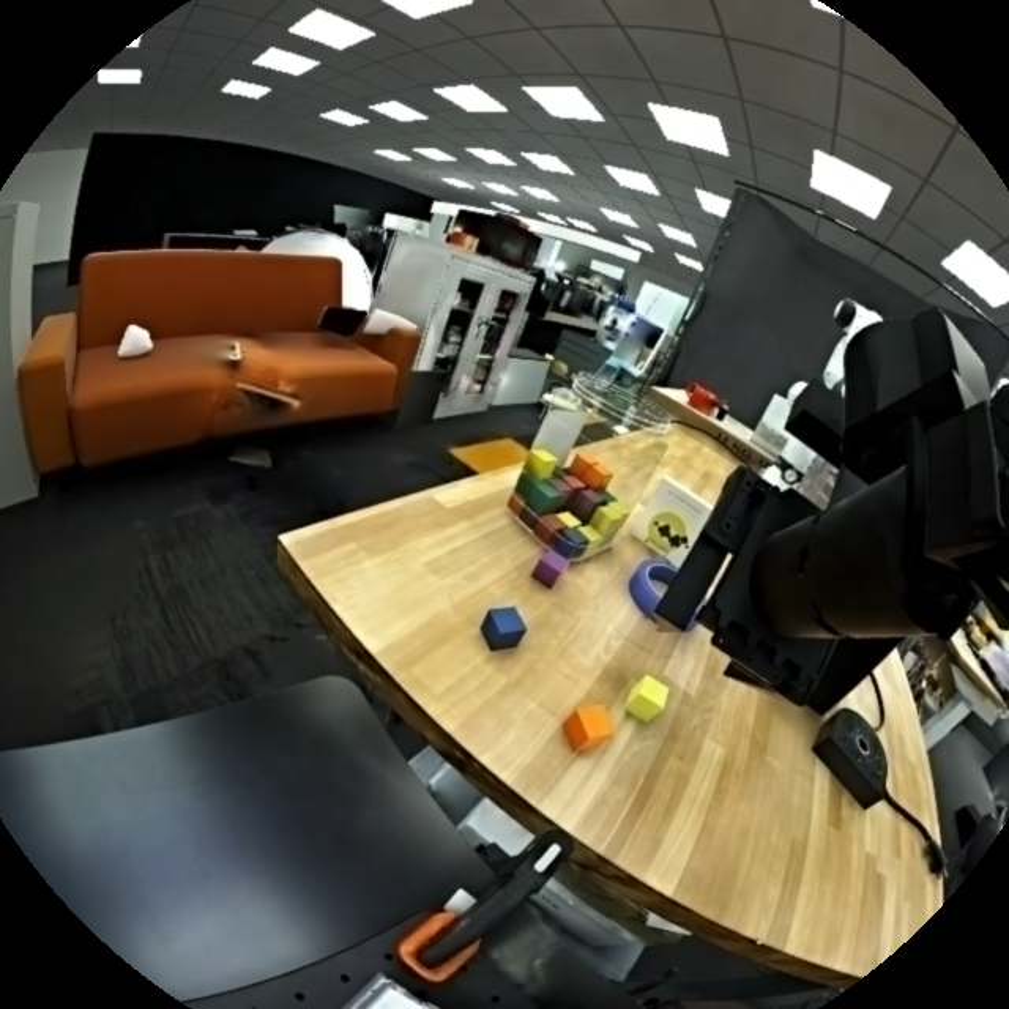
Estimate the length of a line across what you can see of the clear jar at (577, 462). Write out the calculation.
Actual size ≈ 14.2 cm
Endpoints: (534, 438), (640, 497)
Apparent size = √((640 - 534)² + (497 - 438)²) = 121 px
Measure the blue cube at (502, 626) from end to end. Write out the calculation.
Actual size ≈ 3.5 cm
Endpoints: (499, 608), (506, 649)
Apparent size = √((506 - 499)² + (649 - 608)²) = 42 px
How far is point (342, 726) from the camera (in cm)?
21.4
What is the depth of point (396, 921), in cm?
12.4
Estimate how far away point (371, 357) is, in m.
1.858
